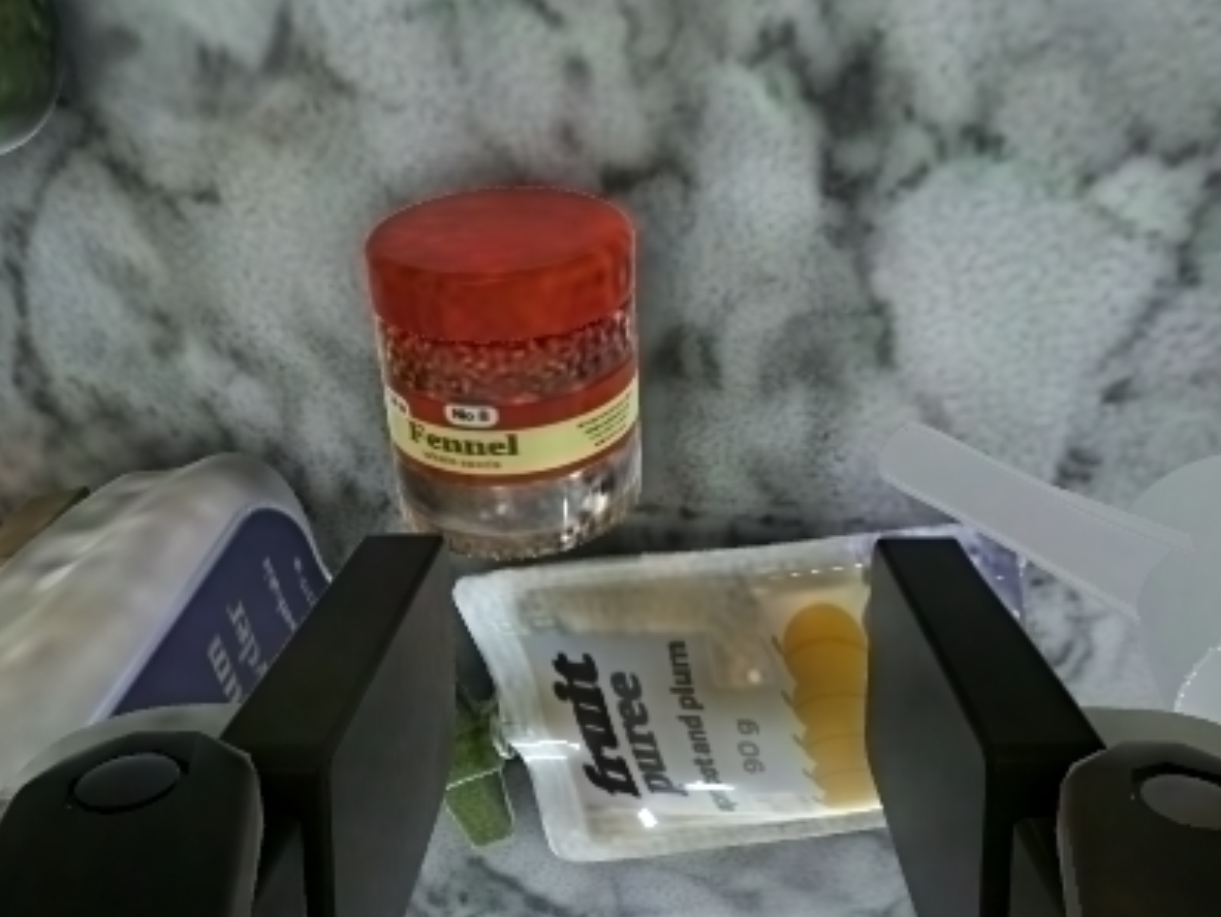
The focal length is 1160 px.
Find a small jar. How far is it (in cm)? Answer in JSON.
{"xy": [512, 438], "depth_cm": 18.2}
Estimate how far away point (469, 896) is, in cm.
29.6
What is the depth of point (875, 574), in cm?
9.9
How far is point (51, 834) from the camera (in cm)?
5.2
